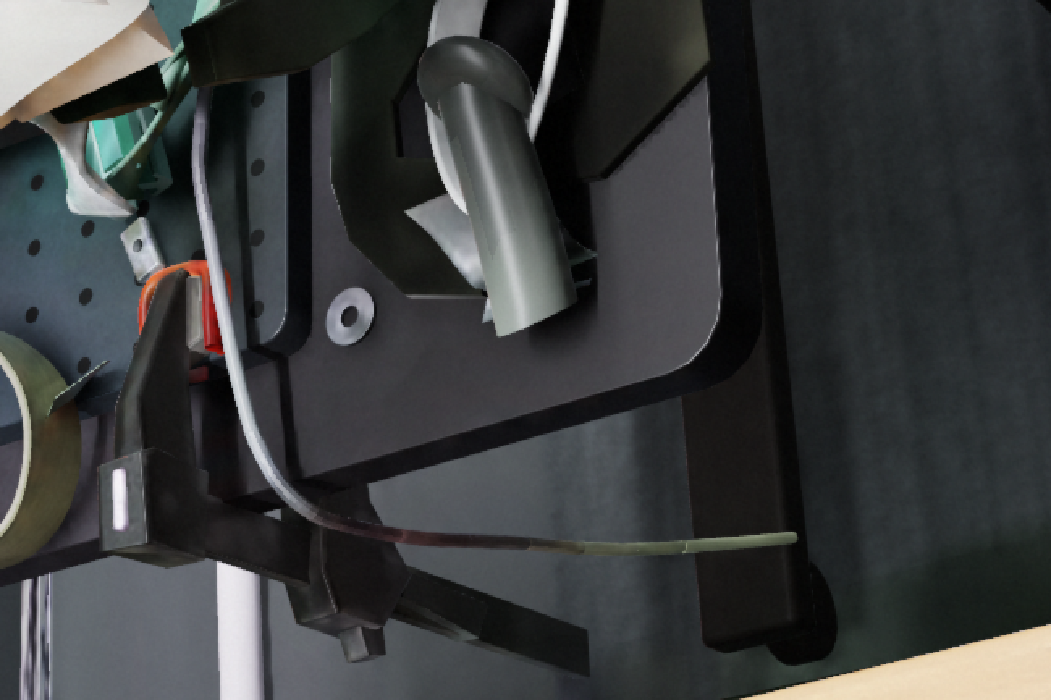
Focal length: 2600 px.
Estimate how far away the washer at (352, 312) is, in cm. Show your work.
Physical span ≈ 1.9 cm
Edge pixels: (337, 344), (364, 289)
Span in the image = √((364 − 337)² + (344 − 289)²) = 61 px
Distance from the camera = focal length × physical span ÷ span in the image = 2600 × 1.9 ÷ 61 = 81.0 cm
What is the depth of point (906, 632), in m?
1.650
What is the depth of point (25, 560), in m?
0.883
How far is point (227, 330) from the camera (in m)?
0.823
